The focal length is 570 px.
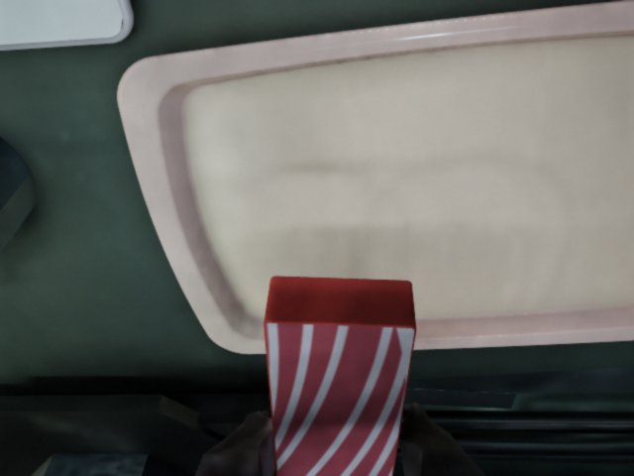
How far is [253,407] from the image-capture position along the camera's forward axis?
283mm

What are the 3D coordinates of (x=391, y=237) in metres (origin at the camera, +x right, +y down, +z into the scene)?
(0.030, 0.000, 0.232)

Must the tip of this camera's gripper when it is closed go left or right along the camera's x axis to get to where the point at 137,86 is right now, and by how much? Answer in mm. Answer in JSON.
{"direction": "left", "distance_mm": 63}

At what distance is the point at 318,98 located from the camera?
19.5 centimetres

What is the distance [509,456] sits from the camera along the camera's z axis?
305 mm

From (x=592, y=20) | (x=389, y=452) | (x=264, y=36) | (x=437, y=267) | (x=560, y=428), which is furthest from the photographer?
(x=560, y=428)

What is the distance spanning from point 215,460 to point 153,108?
0.13 metres

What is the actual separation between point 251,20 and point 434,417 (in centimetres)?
22.8

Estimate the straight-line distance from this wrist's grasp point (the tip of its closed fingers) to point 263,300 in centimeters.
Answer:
13.9

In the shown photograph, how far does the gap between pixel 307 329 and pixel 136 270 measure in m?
0.18

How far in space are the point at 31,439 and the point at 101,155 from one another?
0.17 m

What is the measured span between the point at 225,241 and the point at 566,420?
8.12 inches

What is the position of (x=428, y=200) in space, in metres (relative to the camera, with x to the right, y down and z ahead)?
(0.043, -0.014, 0.219)

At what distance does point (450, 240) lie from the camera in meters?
0.23

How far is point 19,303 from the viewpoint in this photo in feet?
0.92

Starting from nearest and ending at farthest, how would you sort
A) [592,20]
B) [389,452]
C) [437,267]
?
1. [389,452]
2. [592,20]
3. [437,267]

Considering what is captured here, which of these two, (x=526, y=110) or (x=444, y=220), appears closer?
(x=526, y=110)

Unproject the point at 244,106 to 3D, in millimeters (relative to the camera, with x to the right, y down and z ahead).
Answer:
(-25, -46, 198)

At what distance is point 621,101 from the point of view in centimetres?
18.8

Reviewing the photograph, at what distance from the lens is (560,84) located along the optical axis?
186mm

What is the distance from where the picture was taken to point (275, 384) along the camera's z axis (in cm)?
10.4

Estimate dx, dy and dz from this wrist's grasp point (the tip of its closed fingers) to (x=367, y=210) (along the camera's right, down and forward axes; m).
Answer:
(0.016, -0.049, 0.098)

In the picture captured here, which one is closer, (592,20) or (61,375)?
(592,20)

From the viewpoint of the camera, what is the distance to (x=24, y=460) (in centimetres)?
30.9

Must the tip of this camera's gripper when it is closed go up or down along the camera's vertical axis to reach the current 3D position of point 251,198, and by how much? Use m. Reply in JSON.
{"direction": "up", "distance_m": 0.054}

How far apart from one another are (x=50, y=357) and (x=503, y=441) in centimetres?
24.5

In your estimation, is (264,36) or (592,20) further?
(264,36)
